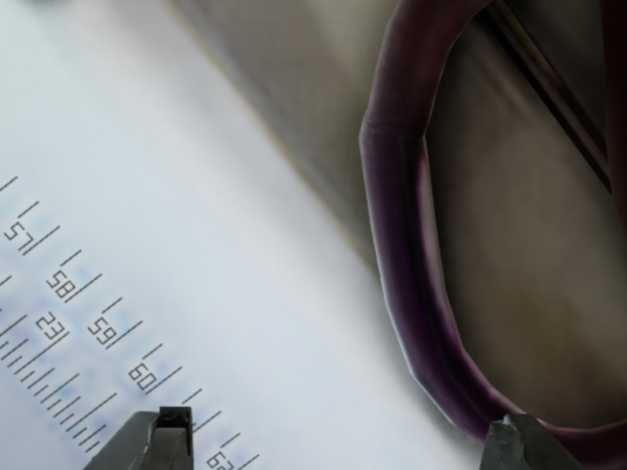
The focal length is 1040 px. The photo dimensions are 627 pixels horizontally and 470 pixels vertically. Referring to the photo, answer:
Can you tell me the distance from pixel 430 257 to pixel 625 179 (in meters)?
0.03

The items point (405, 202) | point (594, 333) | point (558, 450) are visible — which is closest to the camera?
point (558, 450)

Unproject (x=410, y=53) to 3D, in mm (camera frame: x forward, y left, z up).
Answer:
(150, -14, 27)

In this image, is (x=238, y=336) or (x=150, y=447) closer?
(x=150, y=447)

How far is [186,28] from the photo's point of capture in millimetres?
161

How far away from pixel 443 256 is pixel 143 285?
0.05 m

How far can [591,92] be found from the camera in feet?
0.54

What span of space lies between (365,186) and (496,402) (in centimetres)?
4.1

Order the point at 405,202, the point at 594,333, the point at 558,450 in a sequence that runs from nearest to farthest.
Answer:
the point at 558,450 → the point at 405,202 → the point at 594,333

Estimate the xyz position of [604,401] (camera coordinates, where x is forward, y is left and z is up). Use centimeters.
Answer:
(17.9, -5.0, -2.9)

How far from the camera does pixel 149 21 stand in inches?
6.33

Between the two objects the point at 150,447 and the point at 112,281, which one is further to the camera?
the point at 112,281

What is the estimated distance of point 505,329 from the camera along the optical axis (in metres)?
0.17

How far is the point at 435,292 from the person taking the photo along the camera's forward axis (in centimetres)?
16.0

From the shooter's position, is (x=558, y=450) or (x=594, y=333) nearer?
(x=558, y=450)

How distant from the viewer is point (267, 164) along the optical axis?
0.548 ft

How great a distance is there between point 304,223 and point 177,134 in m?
0.03

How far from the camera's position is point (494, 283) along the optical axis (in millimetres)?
173

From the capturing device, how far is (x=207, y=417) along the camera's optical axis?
0.581 ft

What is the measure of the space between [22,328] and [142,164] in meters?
0.03

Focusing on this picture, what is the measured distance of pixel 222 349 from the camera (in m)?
0.17

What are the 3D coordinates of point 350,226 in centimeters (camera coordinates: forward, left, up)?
(17.0, -0.6, 0.1)

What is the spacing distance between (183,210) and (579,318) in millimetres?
69
